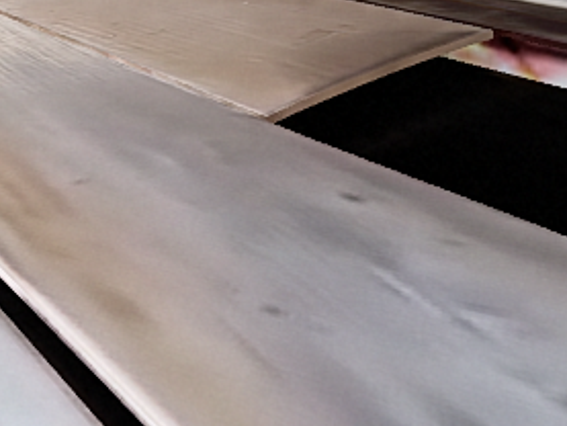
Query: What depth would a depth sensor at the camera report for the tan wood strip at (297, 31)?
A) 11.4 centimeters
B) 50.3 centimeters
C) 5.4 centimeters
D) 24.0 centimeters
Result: D
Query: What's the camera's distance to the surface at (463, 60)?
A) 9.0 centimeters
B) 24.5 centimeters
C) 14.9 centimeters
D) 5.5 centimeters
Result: B
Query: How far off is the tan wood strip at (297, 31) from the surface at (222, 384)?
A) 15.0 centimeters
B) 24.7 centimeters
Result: A
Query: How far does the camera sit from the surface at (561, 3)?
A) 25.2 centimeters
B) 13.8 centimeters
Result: A
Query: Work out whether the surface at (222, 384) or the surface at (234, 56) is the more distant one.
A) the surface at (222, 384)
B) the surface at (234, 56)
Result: B
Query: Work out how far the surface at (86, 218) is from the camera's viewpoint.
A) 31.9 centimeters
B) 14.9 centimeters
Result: B
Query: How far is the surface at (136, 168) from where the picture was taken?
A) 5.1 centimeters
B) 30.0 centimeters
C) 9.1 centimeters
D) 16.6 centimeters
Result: D
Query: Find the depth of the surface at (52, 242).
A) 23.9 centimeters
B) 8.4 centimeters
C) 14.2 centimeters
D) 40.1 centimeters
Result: C
